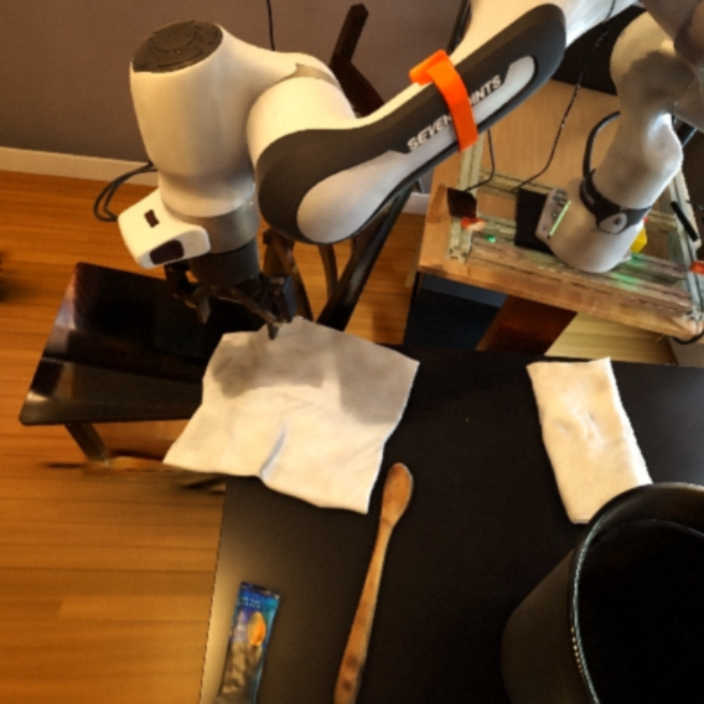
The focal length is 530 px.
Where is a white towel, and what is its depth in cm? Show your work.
Location: (269, 407)
Opposite edges: (202, 379), (384, 443)
Apparent size = sqrt((384 - 202)**2 + (443 - 379)**2) = 193 px
Real size ~ 28.4 cm
Distance from the camera = focal length * real size / apparent size = 530 * 28.4 / 193 = 78.0 cm
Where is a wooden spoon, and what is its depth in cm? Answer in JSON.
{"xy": [402, 492], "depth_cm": 72.1}
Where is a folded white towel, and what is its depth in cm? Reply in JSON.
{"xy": [600, 443], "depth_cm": 75.2}
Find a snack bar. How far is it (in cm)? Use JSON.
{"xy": [250, 629], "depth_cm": 59.7}
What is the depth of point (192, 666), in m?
1.22
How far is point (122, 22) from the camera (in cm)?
157.2
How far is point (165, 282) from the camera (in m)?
1.25
